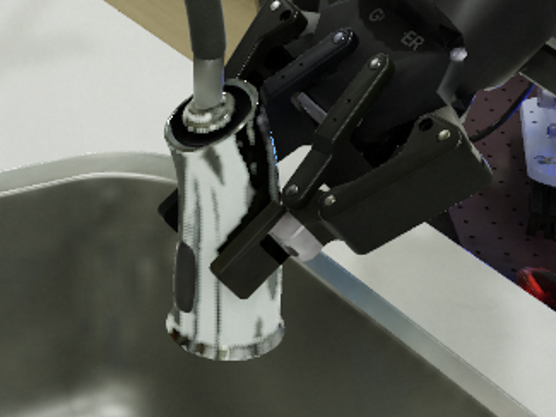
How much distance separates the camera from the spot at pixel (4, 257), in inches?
39.3
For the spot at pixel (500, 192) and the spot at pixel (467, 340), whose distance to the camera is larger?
spot at pixel (500, 192)
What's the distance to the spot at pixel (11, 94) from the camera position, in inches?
42.1
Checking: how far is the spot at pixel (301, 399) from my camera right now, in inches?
38.2
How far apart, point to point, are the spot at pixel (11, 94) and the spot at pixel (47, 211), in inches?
4.8
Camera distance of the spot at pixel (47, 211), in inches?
39.5
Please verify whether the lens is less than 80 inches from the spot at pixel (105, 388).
yes
